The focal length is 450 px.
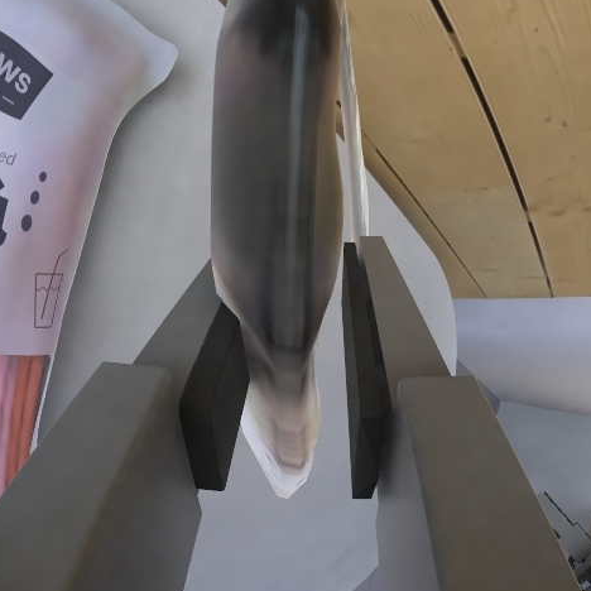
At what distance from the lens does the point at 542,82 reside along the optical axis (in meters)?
0.22

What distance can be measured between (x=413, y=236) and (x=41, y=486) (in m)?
0.42

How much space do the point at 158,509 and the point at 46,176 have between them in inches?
5.52

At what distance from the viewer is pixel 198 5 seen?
20.7 cm

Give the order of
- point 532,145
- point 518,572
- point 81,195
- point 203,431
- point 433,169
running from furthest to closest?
point 433,169, point 532,145, point 81,195, point 203,431, point 518,572

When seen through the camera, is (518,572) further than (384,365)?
No

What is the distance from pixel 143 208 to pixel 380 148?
21.0 centimetres

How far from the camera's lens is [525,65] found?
21.5 cm

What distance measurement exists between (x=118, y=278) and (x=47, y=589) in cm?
19.9

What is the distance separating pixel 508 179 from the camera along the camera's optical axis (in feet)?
1.10

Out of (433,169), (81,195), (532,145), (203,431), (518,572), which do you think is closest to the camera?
(518,572)

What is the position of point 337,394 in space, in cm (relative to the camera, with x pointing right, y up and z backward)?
(3.3, -7.9, -35.2)

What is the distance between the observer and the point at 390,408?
4.0 centimetres

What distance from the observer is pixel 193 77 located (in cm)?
21.5

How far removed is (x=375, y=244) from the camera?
75 millimetres

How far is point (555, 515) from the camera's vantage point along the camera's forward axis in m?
0.33

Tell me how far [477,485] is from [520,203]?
0.40 meters

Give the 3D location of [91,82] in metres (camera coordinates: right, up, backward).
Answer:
(-0.079, 0.078, -0.147)

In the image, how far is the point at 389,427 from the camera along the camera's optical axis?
0.131 feet

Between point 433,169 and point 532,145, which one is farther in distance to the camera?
point 433,169

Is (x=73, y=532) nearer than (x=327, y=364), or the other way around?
(x=73, y=532)

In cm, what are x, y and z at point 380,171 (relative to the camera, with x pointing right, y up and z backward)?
(7.3, 10.6, -37.2)

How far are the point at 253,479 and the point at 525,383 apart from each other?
1.76 m
